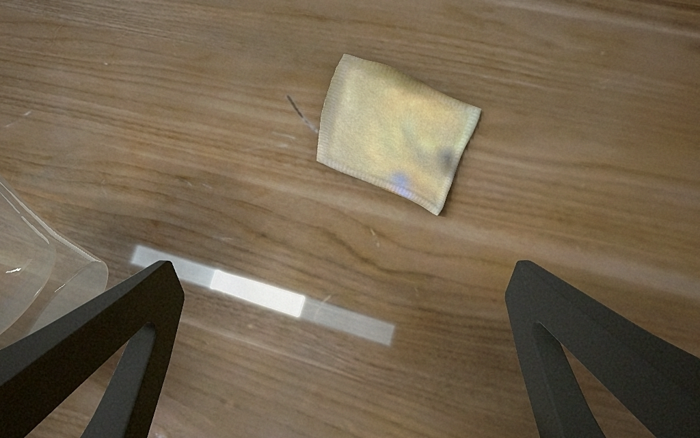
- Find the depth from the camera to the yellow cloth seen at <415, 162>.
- 23.9 cm
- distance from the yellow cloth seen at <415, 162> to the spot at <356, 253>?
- 7.2 cm
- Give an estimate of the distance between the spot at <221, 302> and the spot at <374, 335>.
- 10.7 cm
